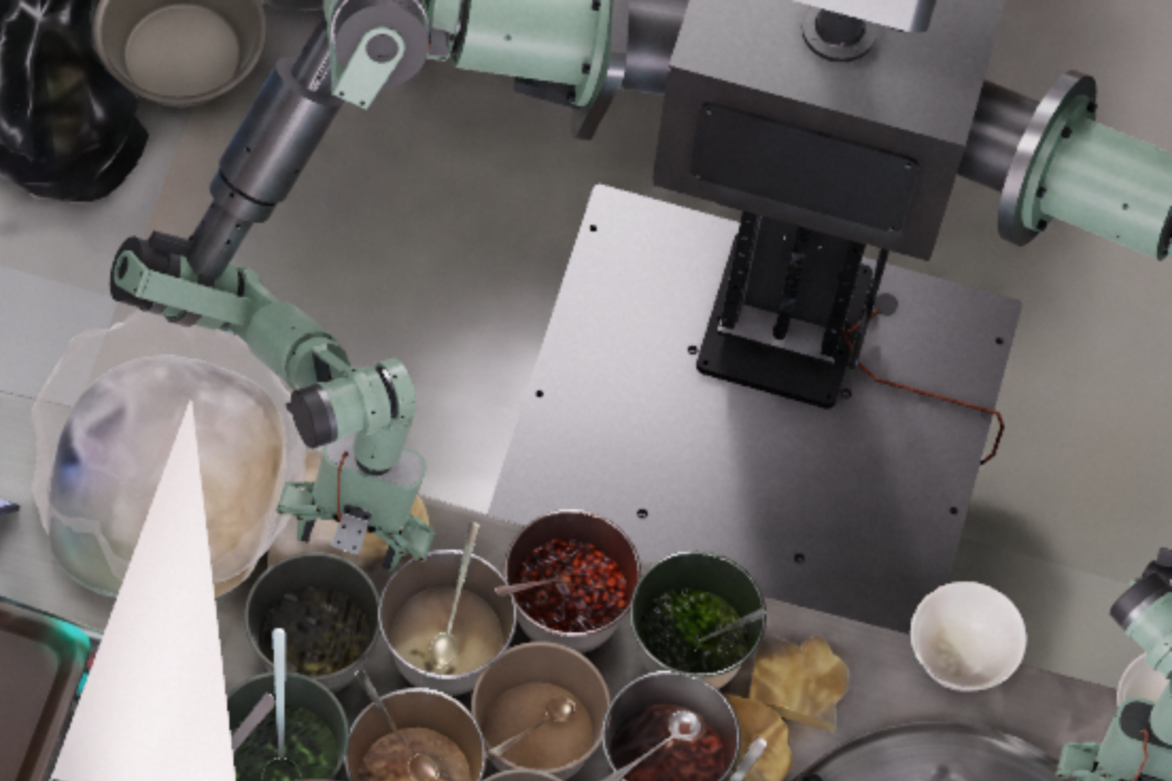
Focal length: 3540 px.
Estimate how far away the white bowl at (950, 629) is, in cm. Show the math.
Actual span: about 11.4 cm
Edges: (911, 636), (1025, 636)
Apparent span = 1025 - 911 = 114 px
Distance = focal length * actual span / apparent span = 3540 * 11.4 / 114 = 354.0 cm
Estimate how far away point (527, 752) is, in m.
3.516
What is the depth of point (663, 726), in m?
3.513
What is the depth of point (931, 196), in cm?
320.8
